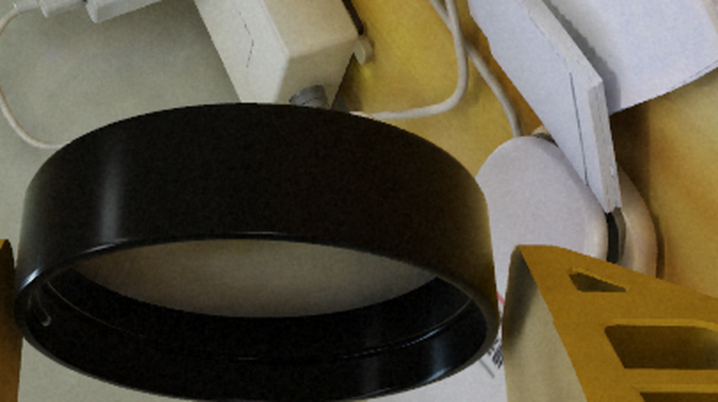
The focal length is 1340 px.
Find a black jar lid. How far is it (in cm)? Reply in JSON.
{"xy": [117, 268], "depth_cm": 14.7}
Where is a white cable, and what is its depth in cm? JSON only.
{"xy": [445, 15], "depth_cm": 35.8}
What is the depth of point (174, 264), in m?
0.147
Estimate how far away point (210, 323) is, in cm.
16.0
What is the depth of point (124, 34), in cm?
53.3
